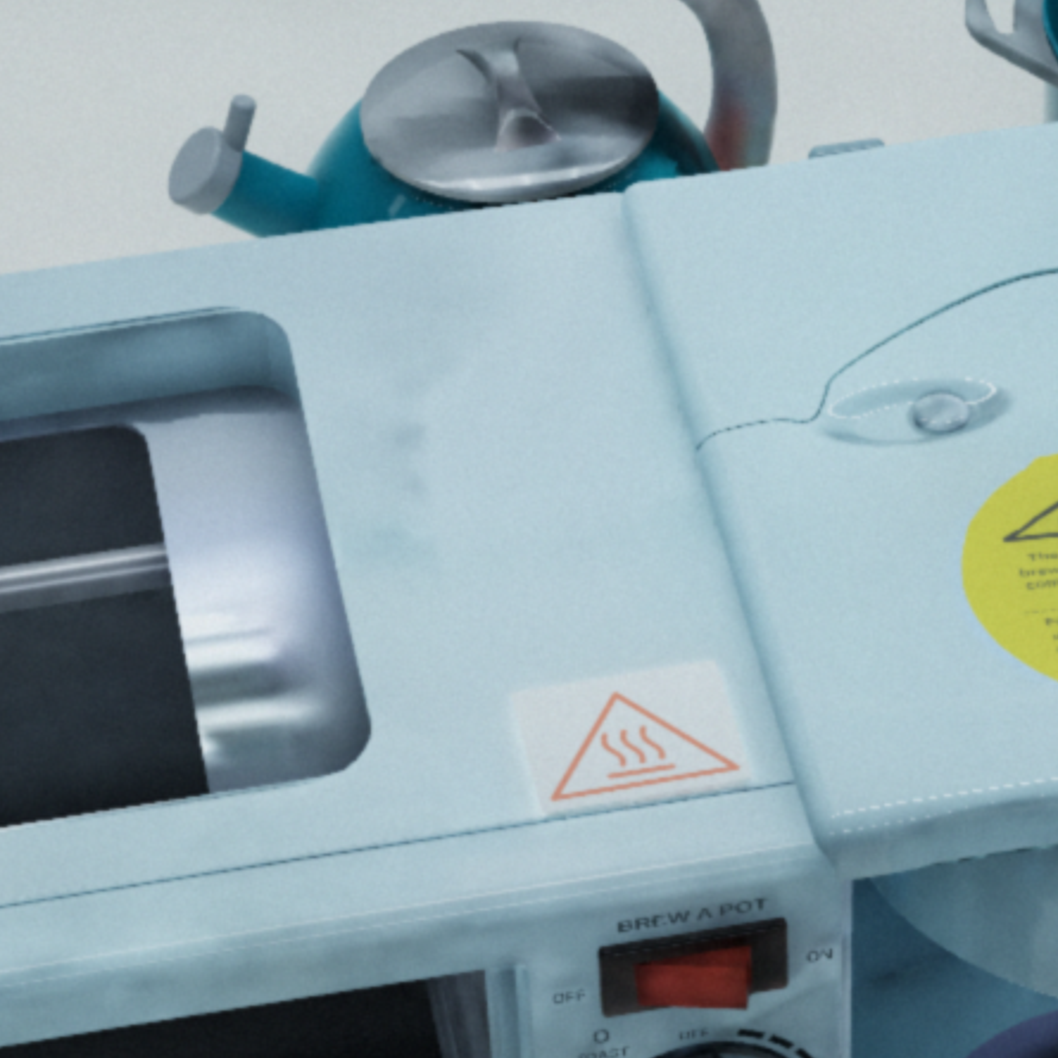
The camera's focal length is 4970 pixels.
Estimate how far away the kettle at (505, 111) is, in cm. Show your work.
Actual span: about 7.1 cm
Edge pixels: (359, 111), (657, 111)
Span in the image = 657 - 359 = 298 px
Depth = focal length * actual span / span in the image = 4970 * 7.1 / 298 = 118.4 cm
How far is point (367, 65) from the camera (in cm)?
132.4
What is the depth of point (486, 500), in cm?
86.9
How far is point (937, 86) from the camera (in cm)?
131.0
